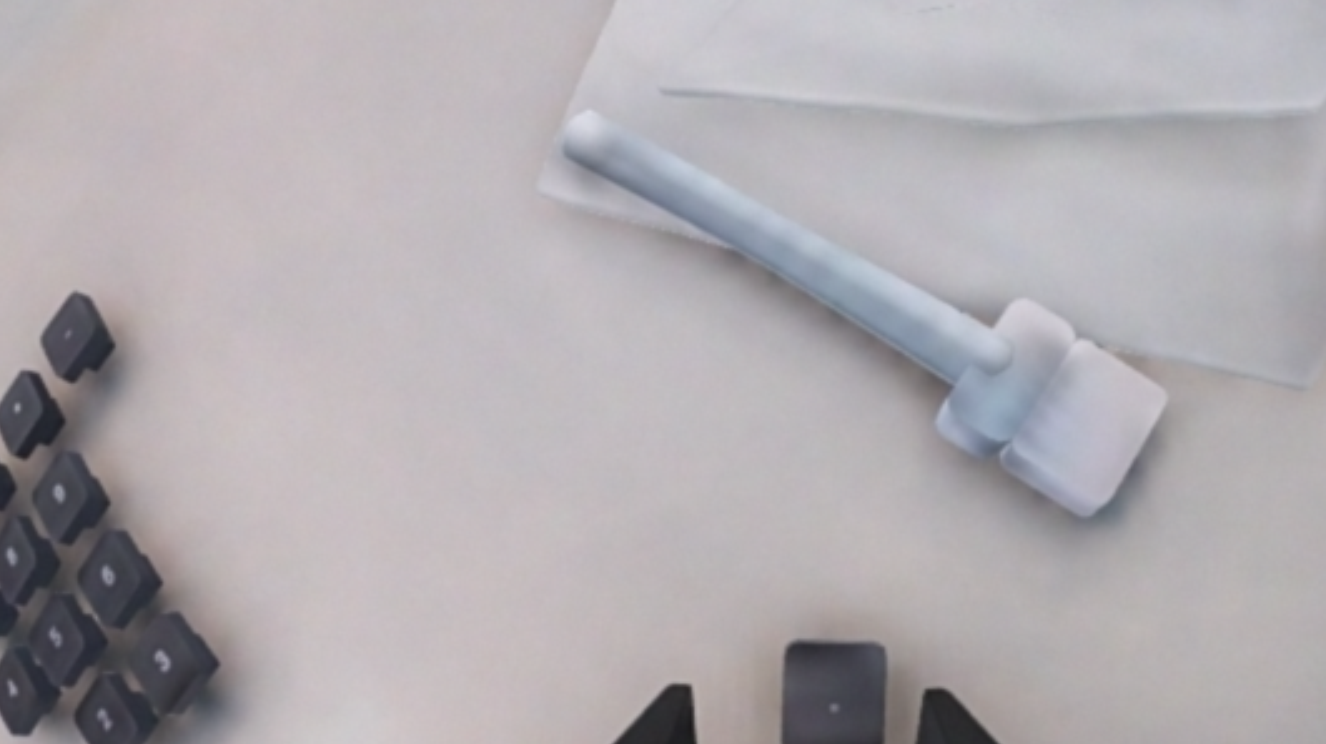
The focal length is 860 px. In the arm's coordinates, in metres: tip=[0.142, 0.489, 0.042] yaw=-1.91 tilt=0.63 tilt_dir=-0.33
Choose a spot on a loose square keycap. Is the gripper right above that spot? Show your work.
Loose square keycap: at (838, 675)
Spot straight below the gripper: (806, 707)
Error right in the image ≈ 0.005 m
Error up in the image ≈ 0.005 m
Image right, in the arm's axes = (cos(yaw), sin(yaw)) = (cos(-1.91), sin(-1.91)) = (-0.333, -0.943)
Image up, in the arm's axes = (-sin(yaw), cos(yaw)) = (0.943, -0.333)
Move = error right * image right + error up * image up = 0.005 * (-0.333, -0.943) + 0.005 * (0.943, -0.333) = (0.003, -0.006) m
Goal = tip + move = (0.142, 0.489) + (0.003, -0.006) = (0.145, 0.483) m
Length of the move = sqrt(0.003^2 + (-0.006)^2) = 0.007 m
Lined up (within 0.02 m)? 0.007 < 0.02, so yes
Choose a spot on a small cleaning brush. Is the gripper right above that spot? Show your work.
Small cleaning brush: at (1038, 404)
Spot straight below the gripper: (806, 707)
Error right in the image ≈ 0.037 m
Error up in the image ≈ 0.048 m
Image right, in the arm's axes = (cos(yaw), sin(yaw)) = (cos(-1.91), sin(-1.91)) = (-0.333, -0.943)
Image up, in the arm's axes = (-sin(yaw), cos(yaw)) = (0.943, -0.333)
Move = error right * image right + error up * image up = 0.037 * (-0.333, -0.943) + 0.048 * (0.943, -0.333) = (0.033, -0.051) m
Goal = tip + move = (0.142, 0.489) + (0.033, -0.051) = (0.175, 0.438) m
Length of the move = sqrt(0.033^2 + (-0.051)^2) = 0.061 m
Lined up (within 0.02 m)? 0.061 >= 0.02, so no
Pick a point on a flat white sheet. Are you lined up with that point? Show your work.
Flat white sheet: at (1086, 6)
Spot straight below the gripper: (806, 707)
Error right in the image ≈ 0.054 m
Error up in the image ≈ 0.128 m
Image right, in the arm's axes = (cos(yaw), sin(yaw)) = (cos(-1.91), sin(-1.91)) = (-0.333, -0.943)
Image up, in the arm's axes = (-sin(yaw), cos(yaw)) = (0.943, -0.333)
Move = error right * image right + error up * image up = 0.054 * (-0.333, -0.943) + 0.128 * (0.943, -0.333) = (0.103, -0.094) m
Goal = tip + move = (0.142, 0.489) + (0.103, -0.094) = (0.245, 0.395) m
Length of the move = sqrt(0.103^2 + (-0.094)^2) = 0.139 m
Lined up (within 0.02 m)? 0.139 >= 0.02, so no
